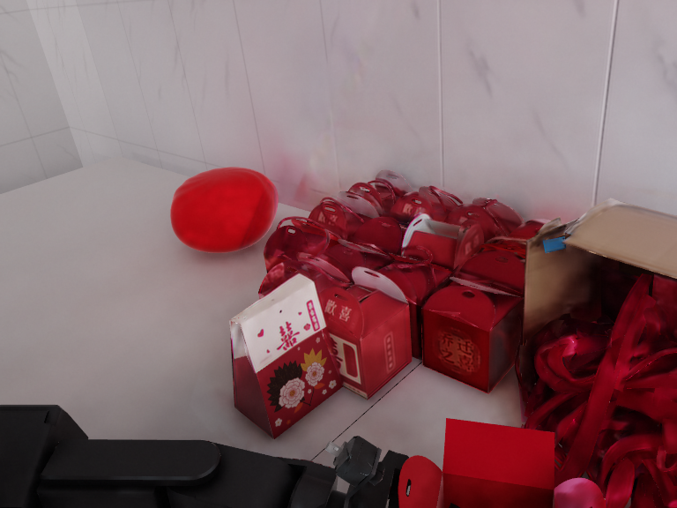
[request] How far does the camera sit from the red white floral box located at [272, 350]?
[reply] ~0.629m.
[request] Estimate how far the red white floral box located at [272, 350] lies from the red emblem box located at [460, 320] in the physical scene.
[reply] ~0.222m.
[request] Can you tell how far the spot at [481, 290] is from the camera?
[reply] ~0.677m.
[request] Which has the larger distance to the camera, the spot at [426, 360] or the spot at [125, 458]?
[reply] The spot at [426, 360].
